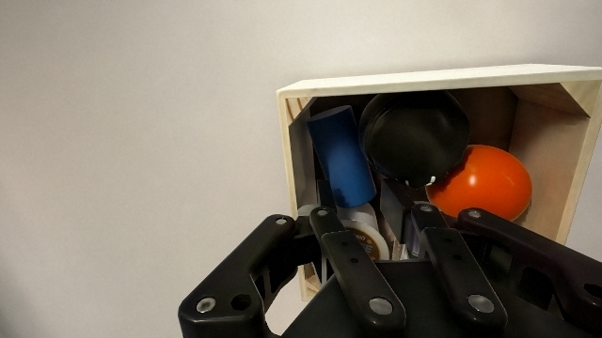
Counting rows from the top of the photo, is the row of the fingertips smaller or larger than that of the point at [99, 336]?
Smaller.
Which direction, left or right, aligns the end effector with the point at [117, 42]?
Left.
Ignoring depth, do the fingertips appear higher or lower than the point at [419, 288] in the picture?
Higher.
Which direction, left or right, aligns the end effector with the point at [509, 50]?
Right.
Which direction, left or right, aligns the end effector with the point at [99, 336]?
Left.
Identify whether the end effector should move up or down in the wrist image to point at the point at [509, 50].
Up.
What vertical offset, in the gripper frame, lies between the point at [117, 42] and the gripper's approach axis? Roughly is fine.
Up 0.09 meters.
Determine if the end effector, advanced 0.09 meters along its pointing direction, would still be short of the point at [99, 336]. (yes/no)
Yes.
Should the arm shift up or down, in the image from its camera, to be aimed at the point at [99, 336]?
Down.
